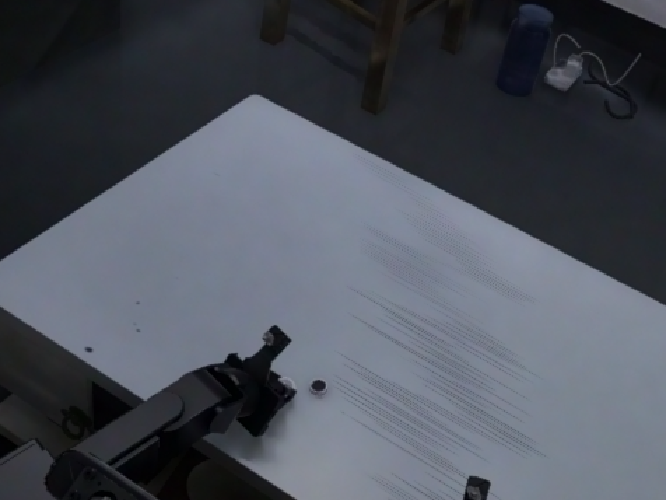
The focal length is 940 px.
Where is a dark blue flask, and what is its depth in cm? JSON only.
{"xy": [525, 30], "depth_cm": 279.6}
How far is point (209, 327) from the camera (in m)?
1.408
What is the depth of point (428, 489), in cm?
127.6
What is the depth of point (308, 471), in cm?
125.8
